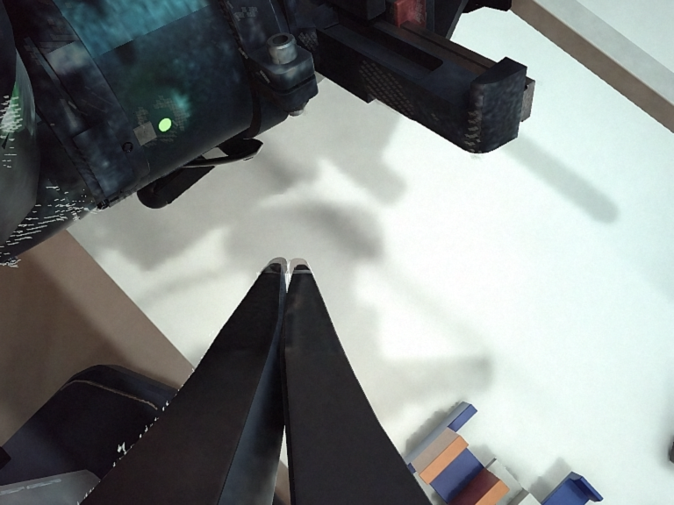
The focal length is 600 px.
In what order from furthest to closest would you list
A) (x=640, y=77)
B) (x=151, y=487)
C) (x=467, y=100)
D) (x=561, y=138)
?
(x=561, y=138) → (x=640, y=77) → (x=467, y=100) → (x=151, y=487)

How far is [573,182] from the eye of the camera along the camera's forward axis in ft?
1.151

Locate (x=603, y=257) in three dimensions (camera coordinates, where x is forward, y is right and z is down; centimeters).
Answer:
(34.3, 15.2, 0.3)

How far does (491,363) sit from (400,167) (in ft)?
0.407

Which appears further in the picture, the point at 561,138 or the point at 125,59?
the point at 561,138

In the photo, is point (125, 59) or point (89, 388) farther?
point (89, 388)

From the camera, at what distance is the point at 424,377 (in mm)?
332

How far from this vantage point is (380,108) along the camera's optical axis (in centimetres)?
36.1

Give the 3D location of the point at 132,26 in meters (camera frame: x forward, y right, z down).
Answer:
(0.127, -0.043, -0.048)

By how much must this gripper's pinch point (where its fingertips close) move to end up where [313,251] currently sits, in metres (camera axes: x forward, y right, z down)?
(0.235, -0.005, -0.007)

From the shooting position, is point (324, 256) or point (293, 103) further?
point (324, 256)

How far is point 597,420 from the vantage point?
12.87 inches

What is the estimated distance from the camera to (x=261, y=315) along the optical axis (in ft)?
0.302

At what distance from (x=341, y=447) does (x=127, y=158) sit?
94 mm

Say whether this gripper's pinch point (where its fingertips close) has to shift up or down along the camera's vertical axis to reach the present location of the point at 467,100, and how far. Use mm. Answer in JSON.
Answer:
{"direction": "up", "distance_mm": 36}

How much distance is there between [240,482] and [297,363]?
0.018 metres

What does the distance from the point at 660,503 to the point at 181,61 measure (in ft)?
1.079

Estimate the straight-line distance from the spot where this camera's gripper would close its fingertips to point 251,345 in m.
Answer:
0.026

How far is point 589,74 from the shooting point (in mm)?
363

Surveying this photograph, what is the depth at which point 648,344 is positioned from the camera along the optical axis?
33.4 cm

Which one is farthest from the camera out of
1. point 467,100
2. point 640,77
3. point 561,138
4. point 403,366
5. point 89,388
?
point 89,388

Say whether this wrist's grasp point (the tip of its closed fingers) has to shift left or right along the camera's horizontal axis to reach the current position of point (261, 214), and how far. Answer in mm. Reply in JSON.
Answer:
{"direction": "left", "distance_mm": 35}

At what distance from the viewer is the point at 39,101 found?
121mm

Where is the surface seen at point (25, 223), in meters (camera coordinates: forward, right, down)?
(0.130, -0.068, -0.006)

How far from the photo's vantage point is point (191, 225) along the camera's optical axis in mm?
350

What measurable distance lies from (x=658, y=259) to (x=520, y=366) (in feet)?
0.331

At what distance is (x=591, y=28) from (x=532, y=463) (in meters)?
0.228
